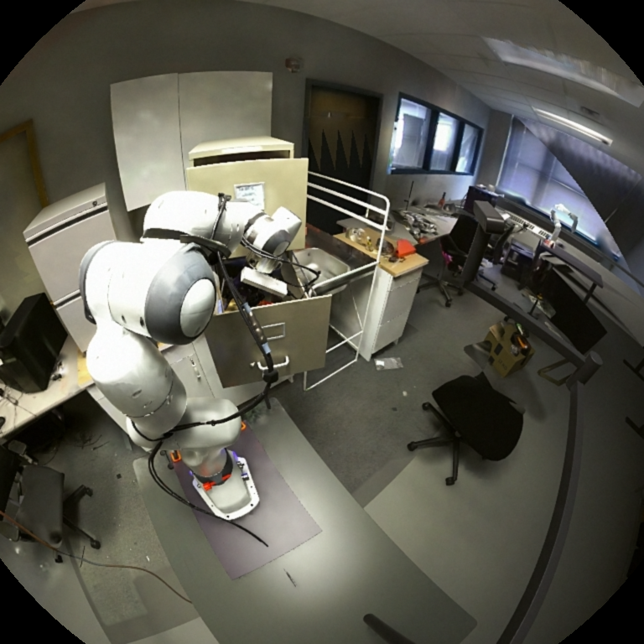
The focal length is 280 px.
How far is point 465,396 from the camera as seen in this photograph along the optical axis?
1491 millimetres

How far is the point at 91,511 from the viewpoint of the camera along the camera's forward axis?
3.494ft

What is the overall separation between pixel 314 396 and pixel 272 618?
161.4 cm

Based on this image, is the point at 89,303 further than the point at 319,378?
No

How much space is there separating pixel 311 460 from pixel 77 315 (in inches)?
44.99

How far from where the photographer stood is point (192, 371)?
4.405 ft

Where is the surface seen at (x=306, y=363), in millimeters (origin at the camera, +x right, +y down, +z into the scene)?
(-50, 134, 884)

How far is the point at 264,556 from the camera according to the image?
21.81 inches

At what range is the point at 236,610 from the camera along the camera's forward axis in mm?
419

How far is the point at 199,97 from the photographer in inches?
42.05

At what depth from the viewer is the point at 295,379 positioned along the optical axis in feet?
6.94

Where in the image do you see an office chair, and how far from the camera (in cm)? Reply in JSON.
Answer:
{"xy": [54, 477], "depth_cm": 83.5}

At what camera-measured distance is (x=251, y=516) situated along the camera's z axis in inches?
25.28

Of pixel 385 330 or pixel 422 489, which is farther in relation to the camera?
pixel 385 330

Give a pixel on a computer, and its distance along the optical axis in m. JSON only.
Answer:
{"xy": [35, 337], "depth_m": 0.945}

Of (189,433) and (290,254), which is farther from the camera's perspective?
(290,254)

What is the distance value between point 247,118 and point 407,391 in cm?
227.0

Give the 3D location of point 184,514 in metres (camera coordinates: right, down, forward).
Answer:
(-0.415, 0.583, 0.618)

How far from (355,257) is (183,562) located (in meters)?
1.83
